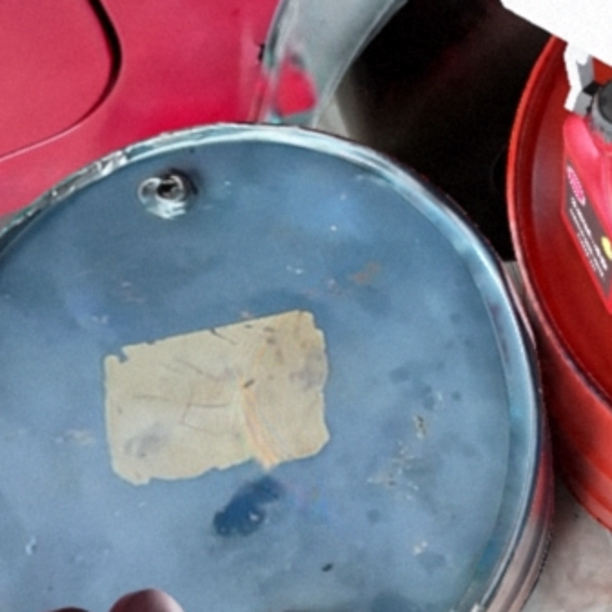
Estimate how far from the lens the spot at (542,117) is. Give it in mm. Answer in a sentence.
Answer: The spot at (542,117) sits about 784 millimeters away.
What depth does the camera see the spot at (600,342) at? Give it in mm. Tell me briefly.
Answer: About 707 millimeters from the camera.
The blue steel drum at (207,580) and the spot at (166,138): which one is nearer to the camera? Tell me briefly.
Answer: The blue steel drum at (207,580), it seems.
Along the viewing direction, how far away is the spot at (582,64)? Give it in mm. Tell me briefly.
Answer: About 532 millimeters from the camera.
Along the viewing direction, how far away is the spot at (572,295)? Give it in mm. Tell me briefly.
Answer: Estimated at 726 millimeters.
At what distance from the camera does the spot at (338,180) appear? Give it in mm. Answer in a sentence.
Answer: The depth is 840 millimeters.
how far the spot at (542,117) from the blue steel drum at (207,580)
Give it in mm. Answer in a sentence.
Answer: It comes to 497 millimeters.
